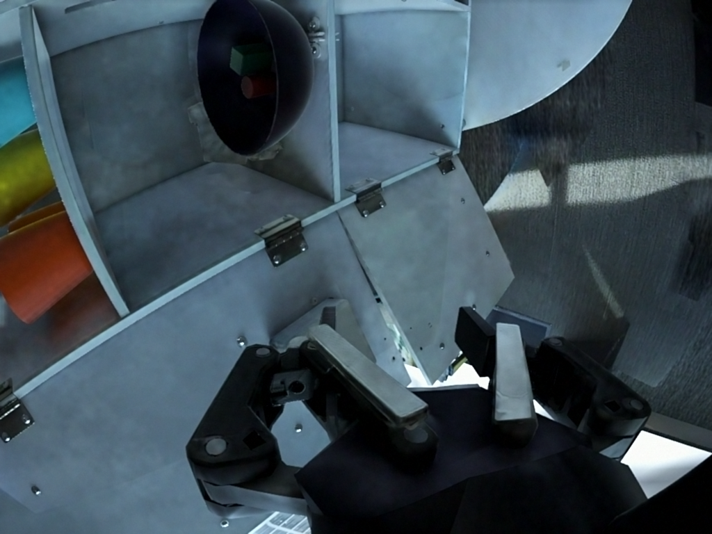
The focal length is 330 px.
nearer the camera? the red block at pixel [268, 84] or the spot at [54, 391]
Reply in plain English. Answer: Pretty sure it's the spot at [54, 391].
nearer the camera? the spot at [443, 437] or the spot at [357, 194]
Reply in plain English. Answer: Pretty sure it's the spot at [443, 437].
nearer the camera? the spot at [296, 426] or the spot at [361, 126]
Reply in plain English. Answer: Pretty sure it's the spot at [296, 426].
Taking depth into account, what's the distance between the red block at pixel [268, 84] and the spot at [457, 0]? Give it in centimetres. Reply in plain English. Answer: Close to 33.6 cm.
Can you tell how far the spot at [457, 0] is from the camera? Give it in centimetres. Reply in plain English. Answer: It's roughly 37.0 cm from the lens.
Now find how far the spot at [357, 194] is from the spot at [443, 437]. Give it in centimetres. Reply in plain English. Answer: Roughly 32.3 cm in a straight line.
